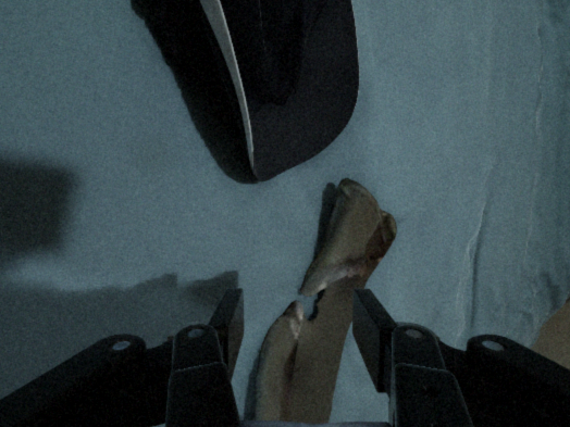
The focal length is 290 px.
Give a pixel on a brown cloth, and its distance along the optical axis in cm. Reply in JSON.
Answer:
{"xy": [283, 378], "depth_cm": 23.4}

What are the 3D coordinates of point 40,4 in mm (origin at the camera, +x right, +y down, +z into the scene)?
(-117, -100, 142)

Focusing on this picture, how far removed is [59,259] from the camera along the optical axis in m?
0.153

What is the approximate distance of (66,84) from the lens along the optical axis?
0.149m

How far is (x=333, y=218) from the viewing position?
256 mm

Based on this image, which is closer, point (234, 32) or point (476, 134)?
point (234, 32)

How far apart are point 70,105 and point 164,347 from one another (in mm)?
136

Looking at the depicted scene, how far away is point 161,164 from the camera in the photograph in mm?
180

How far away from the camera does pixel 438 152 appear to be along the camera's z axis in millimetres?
414

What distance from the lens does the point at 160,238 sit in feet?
0.596

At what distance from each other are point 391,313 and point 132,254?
11.59 inches

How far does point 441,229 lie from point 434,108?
17.6cm

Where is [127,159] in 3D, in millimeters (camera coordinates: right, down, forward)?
(-90, -31, 168)

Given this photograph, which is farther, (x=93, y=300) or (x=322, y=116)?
(x=322, y=116)

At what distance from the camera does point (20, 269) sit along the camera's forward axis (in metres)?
0.144

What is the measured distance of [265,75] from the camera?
19.7 centimetres

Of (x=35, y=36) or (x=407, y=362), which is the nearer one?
(x=407, y=362)

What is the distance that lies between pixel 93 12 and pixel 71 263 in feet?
0.441
